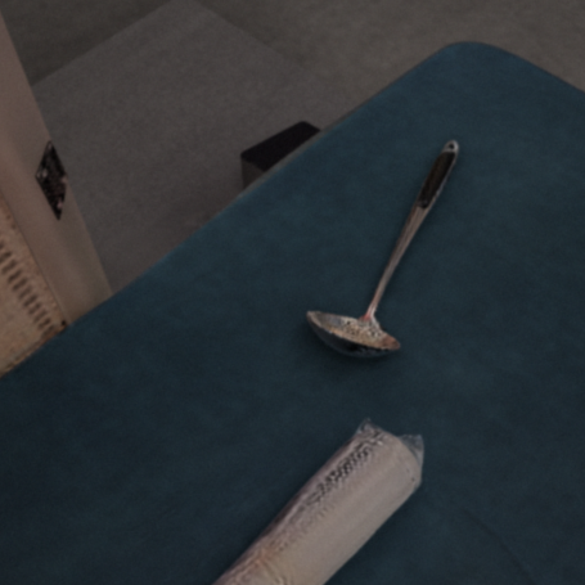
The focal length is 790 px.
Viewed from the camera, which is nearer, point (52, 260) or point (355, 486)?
point (355, 486)

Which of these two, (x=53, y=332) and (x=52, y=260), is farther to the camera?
(x=53, y=332)

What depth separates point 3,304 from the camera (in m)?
0.576

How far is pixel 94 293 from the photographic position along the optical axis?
643 mm

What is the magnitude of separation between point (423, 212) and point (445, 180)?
0.046 meters

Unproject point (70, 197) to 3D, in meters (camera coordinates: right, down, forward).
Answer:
(-0.157, -0.067, 0.567)

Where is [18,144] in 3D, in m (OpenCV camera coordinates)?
(-0.172, -0.093, 0.508)

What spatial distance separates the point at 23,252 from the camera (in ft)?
1.854

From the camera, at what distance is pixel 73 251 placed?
598 millimetres

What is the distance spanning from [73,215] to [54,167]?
0.049 m

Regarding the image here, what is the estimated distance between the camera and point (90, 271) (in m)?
0.625

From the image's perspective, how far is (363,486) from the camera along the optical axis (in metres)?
0.494

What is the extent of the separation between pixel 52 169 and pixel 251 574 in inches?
11.58

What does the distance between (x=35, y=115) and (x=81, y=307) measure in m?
0.181

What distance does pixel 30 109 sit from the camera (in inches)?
19.75

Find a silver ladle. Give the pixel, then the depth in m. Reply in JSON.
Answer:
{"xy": [369, 340], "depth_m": 0.615}

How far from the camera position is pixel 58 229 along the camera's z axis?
574 mm
